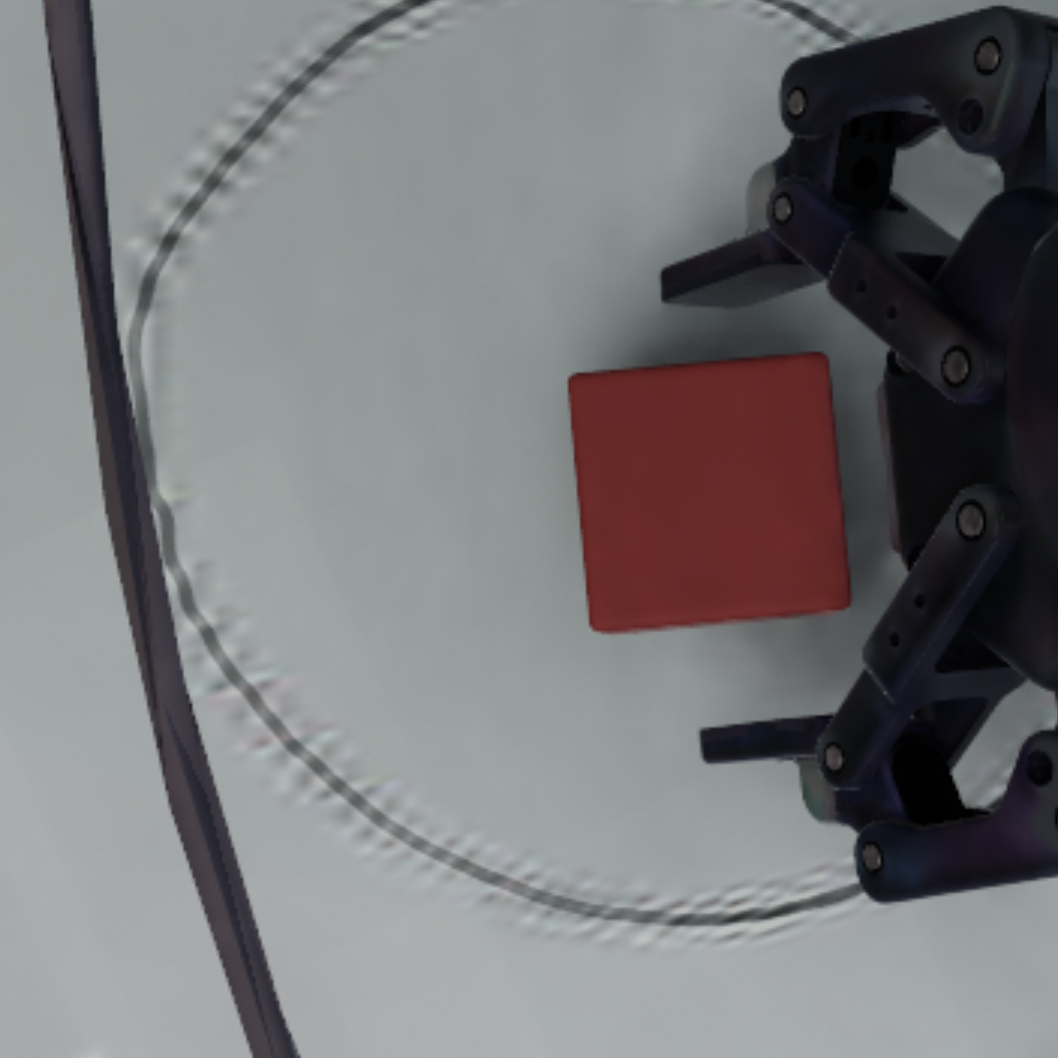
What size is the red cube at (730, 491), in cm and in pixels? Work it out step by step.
Physical span ≈ 5.0 cm
Endpoints: (577, 505), (841, 481)
Span in pixels = √((841 - 577)² + (505 - 481)²) = 265 px
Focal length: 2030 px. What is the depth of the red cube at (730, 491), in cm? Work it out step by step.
Distance from the camera = focal length · physical span / span in pixels = 2030 · 5.0 / 265 = 38.3 cm
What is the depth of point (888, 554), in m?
0.440
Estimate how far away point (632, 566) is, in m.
0.387
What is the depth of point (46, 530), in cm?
43.3
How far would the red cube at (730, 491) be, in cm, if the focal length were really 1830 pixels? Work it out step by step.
Distance from the camera = focal length · physical span / span in pixels = 1830 · 5.0 / 265 = 34.5 cm
